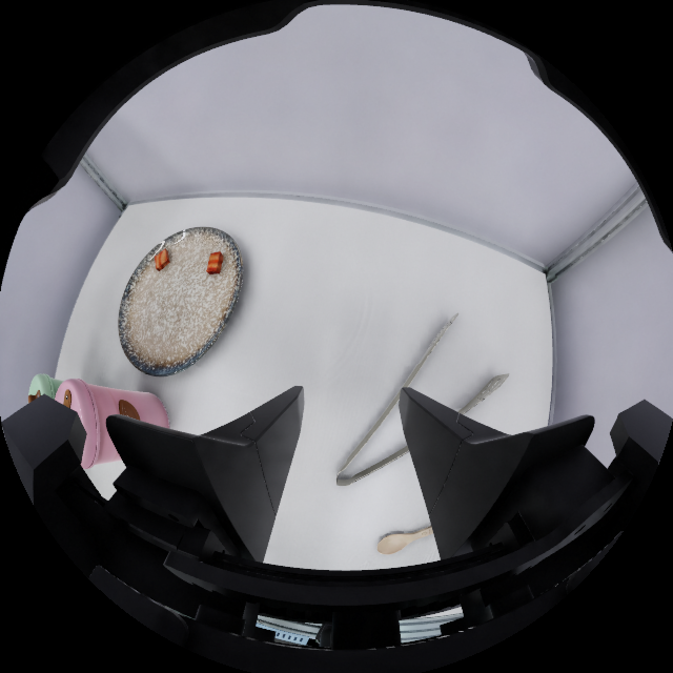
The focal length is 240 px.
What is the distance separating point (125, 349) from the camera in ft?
0.984

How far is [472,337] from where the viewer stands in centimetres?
32.2

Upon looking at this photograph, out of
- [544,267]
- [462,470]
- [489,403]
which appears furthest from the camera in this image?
[544,267]

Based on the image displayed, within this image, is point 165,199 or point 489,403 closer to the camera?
point 489,403

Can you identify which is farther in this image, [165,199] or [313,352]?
[165,199]

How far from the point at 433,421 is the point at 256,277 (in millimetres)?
348

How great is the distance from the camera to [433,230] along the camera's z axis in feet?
1.235

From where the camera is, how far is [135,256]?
1.263ft

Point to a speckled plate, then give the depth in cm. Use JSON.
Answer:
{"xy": [157, 317], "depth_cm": 32.7}

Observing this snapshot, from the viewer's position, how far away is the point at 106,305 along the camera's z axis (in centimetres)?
35.4

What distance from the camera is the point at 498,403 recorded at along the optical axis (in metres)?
0.294

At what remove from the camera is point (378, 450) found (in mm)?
284

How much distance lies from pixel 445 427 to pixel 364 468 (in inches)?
10.23

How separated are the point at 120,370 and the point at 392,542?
0.538 meters

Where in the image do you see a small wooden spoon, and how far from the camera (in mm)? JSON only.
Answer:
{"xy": [394, 541], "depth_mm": 242}

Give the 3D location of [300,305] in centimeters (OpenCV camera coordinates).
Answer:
(-5.2, -4.5, 33.9)

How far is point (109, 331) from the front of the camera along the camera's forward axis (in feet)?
1.104

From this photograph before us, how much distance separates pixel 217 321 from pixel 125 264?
1.142 ft

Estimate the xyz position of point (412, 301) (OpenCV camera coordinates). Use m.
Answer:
(0.113, -0.052, 0.339)
